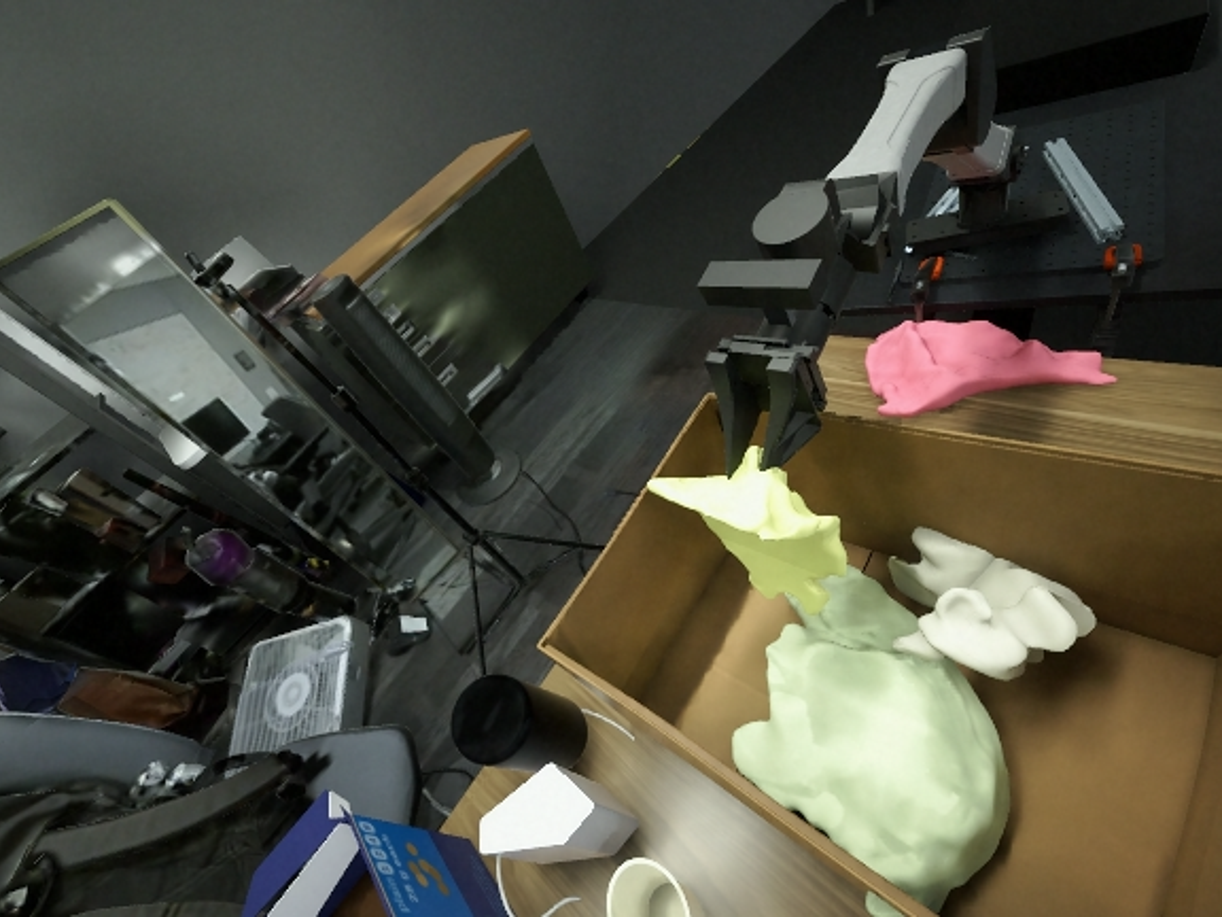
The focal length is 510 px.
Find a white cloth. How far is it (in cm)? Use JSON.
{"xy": [1006, 620], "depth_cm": 47.2}
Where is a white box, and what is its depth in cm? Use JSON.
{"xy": [561, 820], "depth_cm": 51.6}
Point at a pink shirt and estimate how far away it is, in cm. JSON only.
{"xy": [896, 368], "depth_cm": 80.8}
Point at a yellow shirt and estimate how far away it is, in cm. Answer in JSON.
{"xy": [813, 555], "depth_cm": 48.4}
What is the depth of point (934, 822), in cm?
43.0
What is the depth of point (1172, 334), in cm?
135.1
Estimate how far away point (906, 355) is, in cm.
79.1
